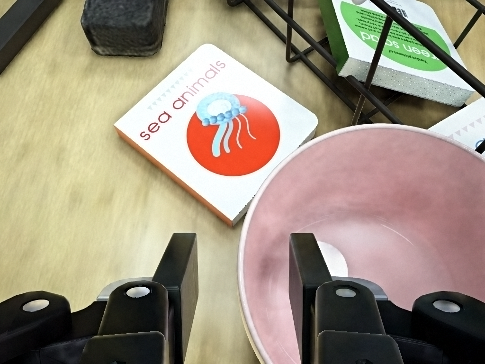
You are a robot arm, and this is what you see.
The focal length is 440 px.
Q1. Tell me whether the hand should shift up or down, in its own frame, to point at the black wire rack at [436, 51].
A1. Move the gripper up.

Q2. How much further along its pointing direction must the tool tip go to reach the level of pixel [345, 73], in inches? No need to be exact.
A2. Pixel [345, 73] is 5 in ahead.

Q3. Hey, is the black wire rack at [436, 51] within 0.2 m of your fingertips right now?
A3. Yes

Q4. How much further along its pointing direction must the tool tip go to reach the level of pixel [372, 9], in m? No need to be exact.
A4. 0.18 m or so.

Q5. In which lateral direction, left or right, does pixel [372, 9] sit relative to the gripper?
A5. Going by the photo, right.

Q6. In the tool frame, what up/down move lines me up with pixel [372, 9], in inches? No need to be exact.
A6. You'd move 4 in up.

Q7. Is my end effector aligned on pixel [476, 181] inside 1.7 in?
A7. No

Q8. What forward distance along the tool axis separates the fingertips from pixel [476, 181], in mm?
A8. Approx. 66 mm.

